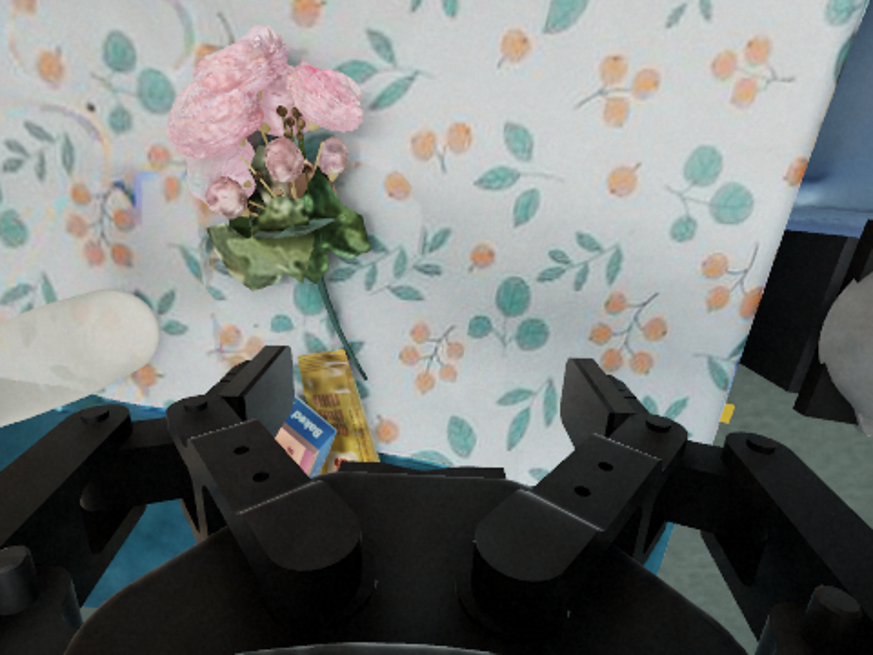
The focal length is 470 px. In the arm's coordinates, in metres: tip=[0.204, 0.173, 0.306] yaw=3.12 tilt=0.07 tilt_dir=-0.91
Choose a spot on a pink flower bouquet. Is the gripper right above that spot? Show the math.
Pink flower bouquet: pixel (219, 99)
Going straight down, the gripper lands at: (448, 261)
Offset right in the image ~ -0.151 m
Offset up in the image ~ 0.112 m
Image right, in the arm's axes = (cos(yaw), sin(yaw)) = (cos(3.12), sin(3.12)) = (-1.000, 0.022)
Image up, in the arm's axes = (-sin(yaw), cos(yaw)) = (-0.022, -1.000)
Move = offset right * image right + offset up * image up = -0.151 * (-1.000, 0.022) + 0.112 * (-0.022, -1.000) = (0.149, -0.115) m
Goal = tip + move = (0.204, 0.173) + (0.149, -0.115) = (0.353, 0.058) m
Distance to move = sqrt(0.149**2 + (-0.115)**2) = 0.188 m
Lined up (within 0.02 m)? 0.188 >= 0.02, so no
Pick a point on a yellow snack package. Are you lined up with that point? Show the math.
Yellow snack package: pixel (331, 390)
Going straight down, the gripper lands at: (448, 261)
Offset right in the image ~ -0.101 m
Offset up in the image ~ -0.120 m
Image right, in the arm's axes = (cos(yaw), sin(yaw)) = (cos(3.12), sin(3.12)) = (-1.000, 0.022)
Image up, in the arm's axes = (-sin(yaw), cos(yaw)) = (-0.022, -1.000)
Move = offset right * image right + offset up * image up = -0.101 * (-1.000, 0.022) + (-0.120) * (-0.022, -1.000) = (0.104, 0.118) m
Goal = tip + move = (0.204, 0.173) + (0.104, 0.118) = (0.308, 0.291) m
Distance to move = sqrt(0.104**2 + 0.118**2) = 0.157 m
Lined up (within 0.02 m)? 0.157 >= 0.02, so no
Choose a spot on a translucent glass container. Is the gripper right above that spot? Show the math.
Translucent glass container: pixel (66, 352)
Going straight down, the gripper lands at: (448, 261)
Offset right in the image ~ -0.275 m
Offset up in the image ~ -0.063 m
Image right, in the arm's axes = (cos(yaw), sin(yaw)) = (cos(3.12), sin(3.12)) = (-1.000, 0.022)
Image up, in the arm's axes = (-sin(yaw), cos(yaw)) = (-0.022, -1.000)
Move = offset right * image right + offset up * image up = -0.275 * (-1.000, 0.022) + (-0.063) * (-0.022, -1.000) = (0.276, 0.057) m
Goal = tip + move = (0.204, 0.173) + (0.276, 0.057) = (0.480, 0.230) m
Distance to move = sqrt(0.276**2 + 0.057**2) = 0.282 m
Lined up (within 0.02 m)? 0.282 >= 0.02, so no
